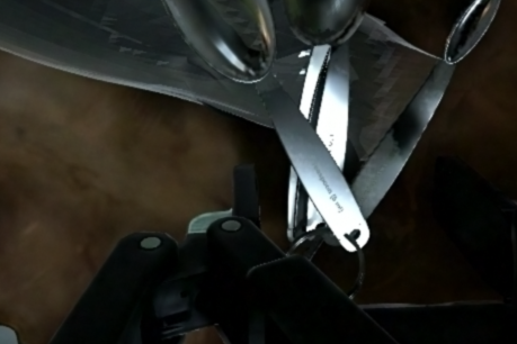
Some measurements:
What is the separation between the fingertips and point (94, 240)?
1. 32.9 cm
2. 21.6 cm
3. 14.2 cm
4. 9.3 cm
4
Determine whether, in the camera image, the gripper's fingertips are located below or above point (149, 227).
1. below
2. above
2
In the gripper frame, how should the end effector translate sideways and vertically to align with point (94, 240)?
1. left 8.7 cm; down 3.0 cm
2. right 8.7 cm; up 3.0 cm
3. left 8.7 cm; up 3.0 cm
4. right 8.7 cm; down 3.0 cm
1
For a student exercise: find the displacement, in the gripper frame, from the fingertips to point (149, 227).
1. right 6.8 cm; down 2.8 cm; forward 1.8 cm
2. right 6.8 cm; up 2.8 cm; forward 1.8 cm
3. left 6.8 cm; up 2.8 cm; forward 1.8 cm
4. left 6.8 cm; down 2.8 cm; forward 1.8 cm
4
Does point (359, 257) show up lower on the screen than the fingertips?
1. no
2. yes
2
